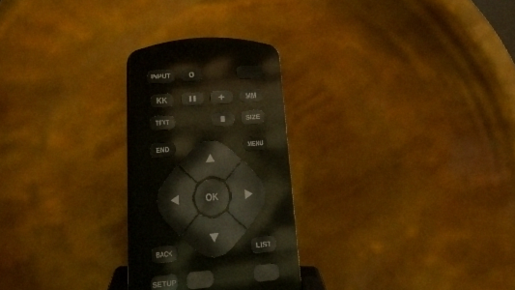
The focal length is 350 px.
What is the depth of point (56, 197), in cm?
22.9
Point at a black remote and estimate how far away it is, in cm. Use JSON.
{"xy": [232, 275], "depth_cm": 10.8}
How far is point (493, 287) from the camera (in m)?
0.160
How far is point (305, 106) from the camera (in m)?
0.246
